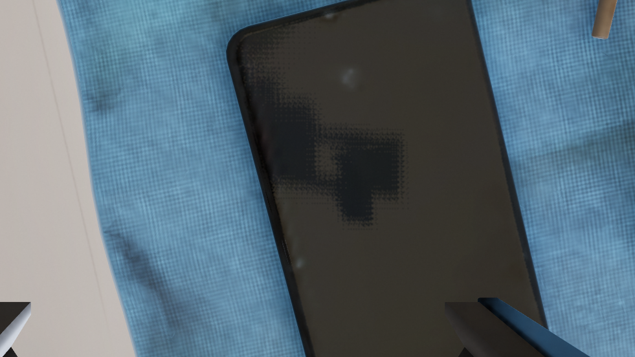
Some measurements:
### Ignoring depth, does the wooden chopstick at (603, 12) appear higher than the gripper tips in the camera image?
yes

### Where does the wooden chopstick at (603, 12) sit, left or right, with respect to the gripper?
right

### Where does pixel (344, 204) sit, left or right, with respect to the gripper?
right

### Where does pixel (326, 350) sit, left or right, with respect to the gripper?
right

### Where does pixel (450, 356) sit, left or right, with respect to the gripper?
right

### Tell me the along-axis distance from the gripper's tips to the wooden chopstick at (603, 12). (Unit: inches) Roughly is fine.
3

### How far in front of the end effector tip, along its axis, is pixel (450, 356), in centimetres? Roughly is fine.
7

